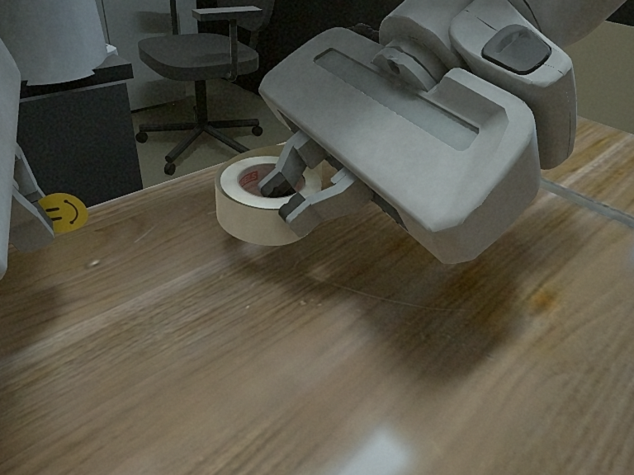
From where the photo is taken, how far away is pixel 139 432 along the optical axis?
20.5 cm

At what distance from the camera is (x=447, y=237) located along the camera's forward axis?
205 millimetres

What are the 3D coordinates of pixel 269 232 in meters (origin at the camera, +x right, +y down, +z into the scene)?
(-0.029, -0.003, 0.276)

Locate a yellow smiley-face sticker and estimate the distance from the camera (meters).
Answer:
(59, 210), 0.237 meters

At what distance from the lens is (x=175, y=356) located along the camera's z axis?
0.24 meters

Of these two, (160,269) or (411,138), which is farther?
(160,269)

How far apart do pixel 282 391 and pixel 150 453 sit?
6.6cm

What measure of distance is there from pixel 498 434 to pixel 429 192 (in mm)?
122

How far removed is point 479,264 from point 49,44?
0.49m

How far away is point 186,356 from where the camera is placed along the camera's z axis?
0.788 feet

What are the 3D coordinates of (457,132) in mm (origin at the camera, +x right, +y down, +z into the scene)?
(70, -52, 228)

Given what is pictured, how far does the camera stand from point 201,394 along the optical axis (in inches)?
8.79

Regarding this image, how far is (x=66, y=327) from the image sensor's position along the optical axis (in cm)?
24.7

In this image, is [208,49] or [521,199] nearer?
[521,199]

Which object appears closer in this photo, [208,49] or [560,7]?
[560,7]

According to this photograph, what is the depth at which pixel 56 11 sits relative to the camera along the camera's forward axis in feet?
1.56

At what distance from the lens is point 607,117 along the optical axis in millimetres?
1541

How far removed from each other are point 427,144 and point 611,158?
1.217ft
